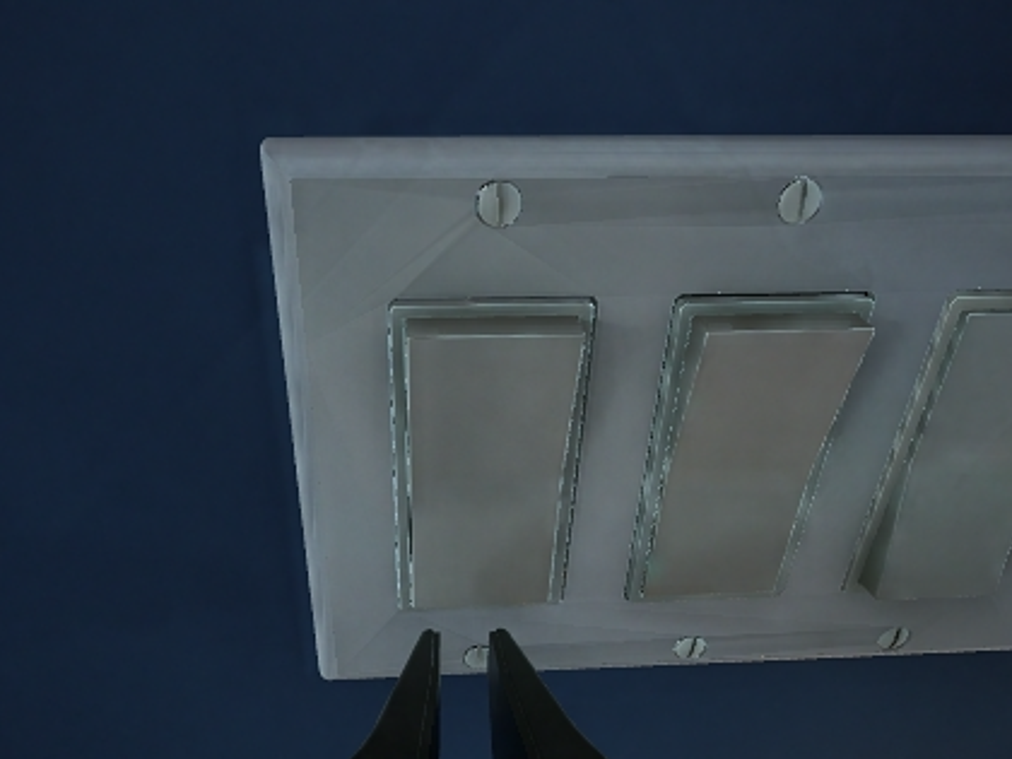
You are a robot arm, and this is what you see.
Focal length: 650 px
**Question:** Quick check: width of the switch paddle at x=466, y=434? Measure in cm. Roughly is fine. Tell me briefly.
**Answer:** Something like 3 centimeters.

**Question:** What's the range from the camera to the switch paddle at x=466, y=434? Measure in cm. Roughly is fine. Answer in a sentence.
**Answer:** Its depth is about 11 centimeters.

